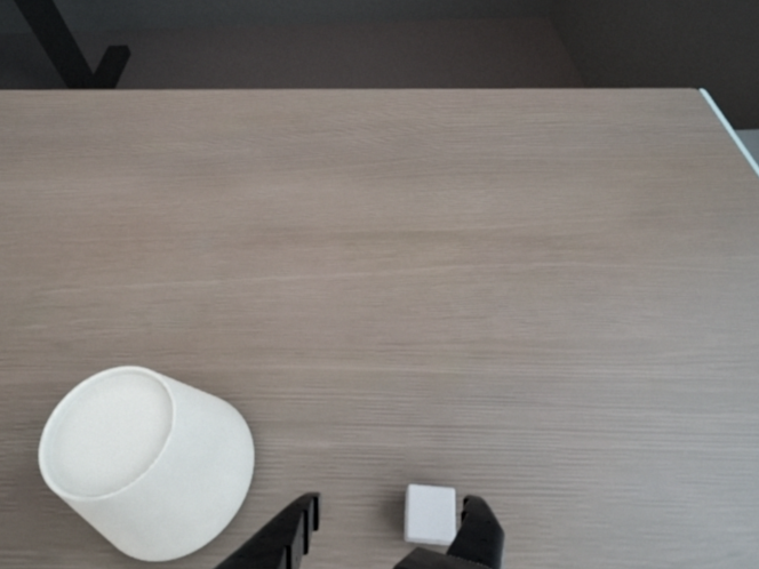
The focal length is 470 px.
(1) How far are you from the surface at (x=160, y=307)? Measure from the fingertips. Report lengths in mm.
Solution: 174
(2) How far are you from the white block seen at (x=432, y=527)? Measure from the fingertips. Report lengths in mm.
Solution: 46
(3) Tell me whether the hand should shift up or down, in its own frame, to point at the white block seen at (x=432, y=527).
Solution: down
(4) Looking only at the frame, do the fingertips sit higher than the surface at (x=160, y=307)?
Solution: no
